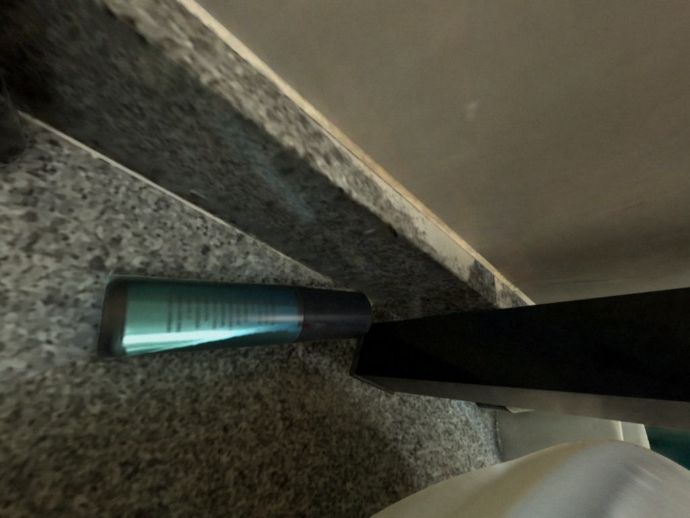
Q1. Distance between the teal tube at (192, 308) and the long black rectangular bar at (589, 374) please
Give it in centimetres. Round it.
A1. Approx. 13 centimetres

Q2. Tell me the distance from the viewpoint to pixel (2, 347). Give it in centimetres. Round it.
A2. Approx. 9 centimetres

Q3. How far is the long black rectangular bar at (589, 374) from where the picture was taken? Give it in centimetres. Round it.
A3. Approx. 9 centimetres

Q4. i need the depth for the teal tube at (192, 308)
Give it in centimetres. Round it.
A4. Approx. 10 centimetres

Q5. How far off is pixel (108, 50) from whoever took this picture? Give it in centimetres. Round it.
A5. Approx. 8 centimetres

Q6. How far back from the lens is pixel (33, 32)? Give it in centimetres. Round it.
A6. Approx. 8 centimetres

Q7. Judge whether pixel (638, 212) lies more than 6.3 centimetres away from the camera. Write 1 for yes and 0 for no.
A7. 1

